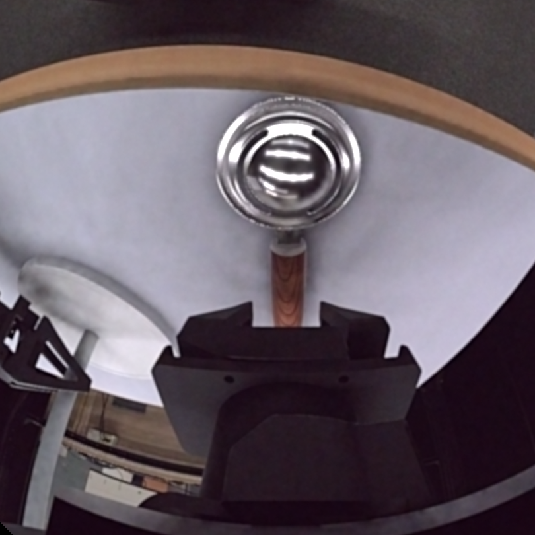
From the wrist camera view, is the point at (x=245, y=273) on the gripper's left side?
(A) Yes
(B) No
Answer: (A)
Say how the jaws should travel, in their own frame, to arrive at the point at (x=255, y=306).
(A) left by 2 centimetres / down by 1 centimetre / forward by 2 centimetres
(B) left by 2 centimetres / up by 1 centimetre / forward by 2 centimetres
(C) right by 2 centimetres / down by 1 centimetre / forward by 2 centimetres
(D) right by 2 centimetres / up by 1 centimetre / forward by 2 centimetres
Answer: (A)
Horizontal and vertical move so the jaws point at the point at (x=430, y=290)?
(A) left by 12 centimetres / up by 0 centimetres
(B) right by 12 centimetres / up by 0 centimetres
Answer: (B)
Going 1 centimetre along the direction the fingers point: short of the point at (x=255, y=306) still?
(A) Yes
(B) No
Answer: (A)
